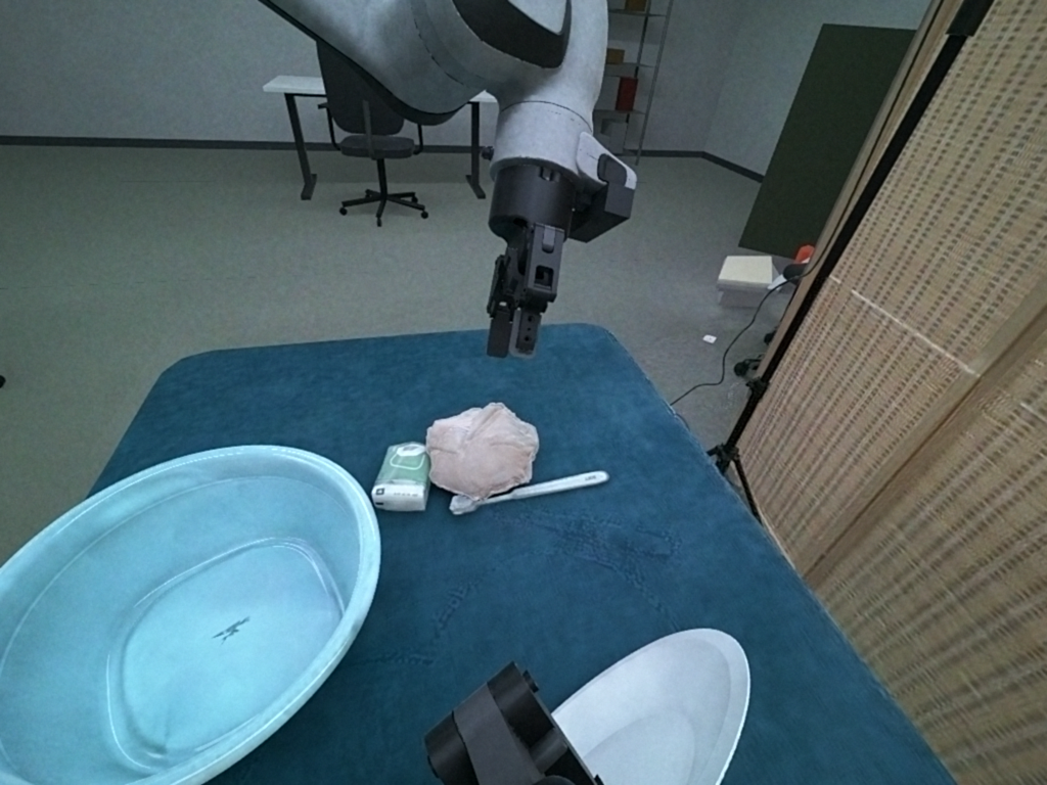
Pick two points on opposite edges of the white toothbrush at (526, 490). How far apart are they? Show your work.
Physical size: about 19.0 cm
Opposite edges: (449, 506), (608, 474)
Size in the image = sqrt((608 - 449)^2 + (506 - 474)^2) = 162 px
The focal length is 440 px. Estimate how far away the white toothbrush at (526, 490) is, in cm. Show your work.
Depth = focal length * physical size / size in the image = 440 * 19.0 / 162 = 51.6 cm
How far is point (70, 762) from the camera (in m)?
0.28
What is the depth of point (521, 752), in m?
0.09
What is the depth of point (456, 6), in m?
0.30
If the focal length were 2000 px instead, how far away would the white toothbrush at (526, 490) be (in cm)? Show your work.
Depth = focal length * physical size / size in the image = 2000 * 19.0 / 162 = 234.6 cm
